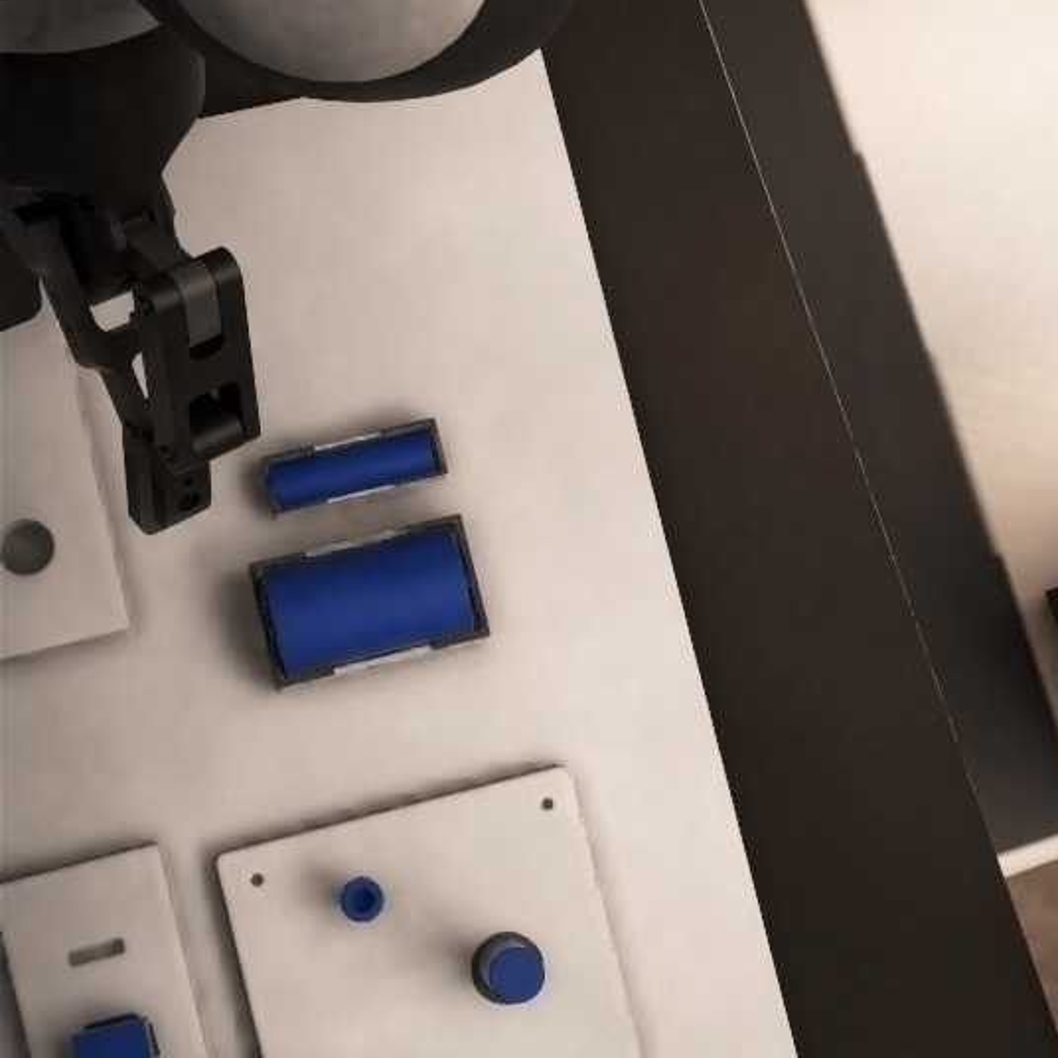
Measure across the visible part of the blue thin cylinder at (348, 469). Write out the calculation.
Physical size ≈ 5.0 cm
Opposite edges: (272, 487), (433, 449)
Size in pixels = √((433 - 272)² + (487 - 449)²) = 165 px
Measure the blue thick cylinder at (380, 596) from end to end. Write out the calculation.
Physical size ≈ 6.2 cm
Opposite edges: (272, 623), (471, 575)
Size in pixels = √((471 - 272)² + (623 - 575)²) = 205 px
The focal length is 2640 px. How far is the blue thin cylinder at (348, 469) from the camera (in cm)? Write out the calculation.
Distance from the camera = focal length · physical size / size in pixels = 2640 · 5.0 / 165 = 80.0 cm
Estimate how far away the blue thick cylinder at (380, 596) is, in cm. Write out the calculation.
Distance from the camera = focal length · physical size / size in pixels = 2640 · 6.2 / 205 = 79.8 cm
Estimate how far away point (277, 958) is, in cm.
79.5
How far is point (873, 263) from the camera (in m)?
1.46
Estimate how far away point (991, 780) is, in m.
1.44
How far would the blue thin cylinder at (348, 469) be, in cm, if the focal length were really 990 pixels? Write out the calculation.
Distance from the camera = focal length · physical size / size in pixels = 990 · 5.0 / 165 = 30.0 cm
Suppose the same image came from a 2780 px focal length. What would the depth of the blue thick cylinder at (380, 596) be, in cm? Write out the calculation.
Distance from the camera = focal length · physical size / size in pixels = 2780 · 6.2 / 205 = 84.1 cm
